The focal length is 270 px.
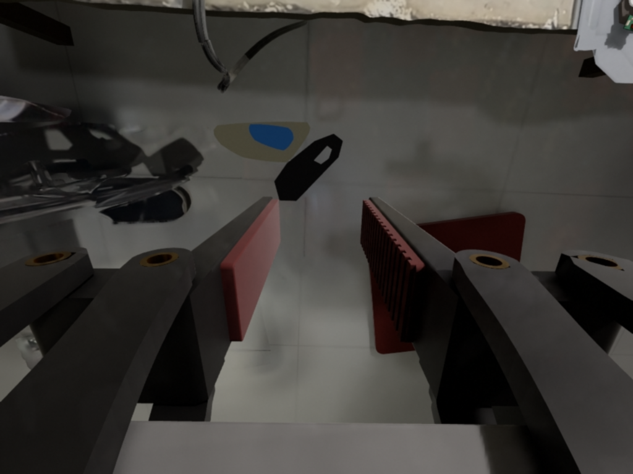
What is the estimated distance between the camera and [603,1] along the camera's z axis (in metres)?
0.201

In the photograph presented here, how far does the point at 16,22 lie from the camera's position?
533 millimetres

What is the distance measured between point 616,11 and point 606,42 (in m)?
0.021

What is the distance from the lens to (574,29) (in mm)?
212

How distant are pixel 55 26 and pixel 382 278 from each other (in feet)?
3.132

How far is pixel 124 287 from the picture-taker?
1.49 inches

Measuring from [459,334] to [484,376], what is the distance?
0.036 ft

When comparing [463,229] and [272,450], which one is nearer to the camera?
[272,450]

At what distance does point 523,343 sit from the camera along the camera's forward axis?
0.091 ft

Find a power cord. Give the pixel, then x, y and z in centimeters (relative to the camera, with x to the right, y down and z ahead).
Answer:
(212, 58), at (-8.5, -14.6, 21.9)

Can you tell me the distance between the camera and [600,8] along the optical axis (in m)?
0.203

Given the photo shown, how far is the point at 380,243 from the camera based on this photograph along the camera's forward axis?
0.088m

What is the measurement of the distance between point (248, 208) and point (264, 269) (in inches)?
0.99

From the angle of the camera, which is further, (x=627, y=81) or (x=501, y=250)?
(x=501, y=250)

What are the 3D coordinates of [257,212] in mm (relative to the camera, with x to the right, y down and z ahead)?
(-21, -9, 96)

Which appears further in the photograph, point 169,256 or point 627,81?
point 627,81

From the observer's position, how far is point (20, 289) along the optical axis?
0.122 feet

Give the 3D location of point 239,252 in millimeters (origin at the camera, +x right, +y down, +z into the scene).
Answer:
(-19, 4, 64)
